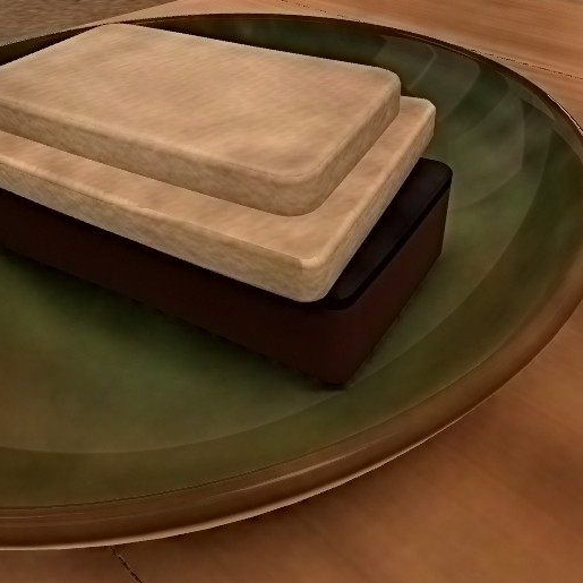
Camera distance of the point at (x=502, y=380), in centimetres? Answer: About 8.7 centimeters from the camera.
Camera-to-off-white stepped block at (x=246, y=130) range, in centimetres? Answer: Maybe 12.5 centimeters.
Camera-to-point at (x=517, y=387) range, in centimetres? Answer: Estimated at 15.6 centimeters.
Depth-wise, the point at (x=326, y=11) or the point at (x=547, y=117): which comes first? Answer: The closer one is the point at (x=547, y=117).
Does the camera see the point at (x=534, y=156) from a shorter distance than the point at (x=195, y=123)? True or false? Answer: false
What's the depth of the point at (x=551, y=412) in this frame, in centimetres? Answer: About 14.9 centimeters from the camera.
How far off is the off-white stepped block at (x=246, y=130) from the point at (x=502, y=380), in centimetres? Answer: They're about 7.3 centimeters apart.
